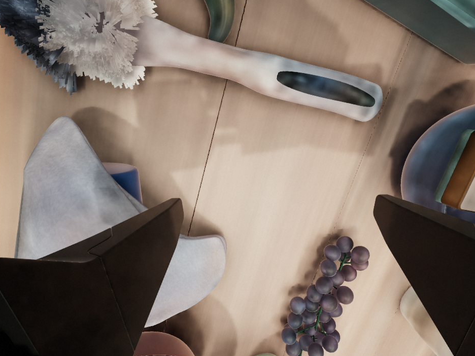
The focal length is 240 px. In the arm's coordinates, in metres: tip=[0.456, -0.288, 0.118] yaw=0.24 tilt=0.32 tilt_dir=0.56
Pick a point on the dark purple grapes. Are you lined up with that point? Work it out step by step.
Dark purple grapes: pixel (307, 315)
Going straight down, the gripper lands at: (230, 159)
Offset right in the picture ≈ 0.071 m
Offset up in the picture ≈ -0.174 m
Picture right, in the arm's axes = (cos(yaw), sin(yaw)) = (cos(0.24), sin(0.24)) = (0.971, 0.238)
Picture up, in the arm's axes = (-sin(yaw), cos(yaw)) = (-0.238, 0.971)
Move = offset right · picture right + offset up · picture up = 0.071 · (0.971, 0.238) + (-0.174) · (-0.238, 0.971) = (0.110, -0.152) m
New position = tip + move = (0.456, -0.288) + (0.110, -0.152) = (0.566, -0.440) m
Distance to move = √(0.110² + (-0.152)²) = 0.188 m
Lined up (within 0.02 m)? 0.188 ≥ 0.02, so no
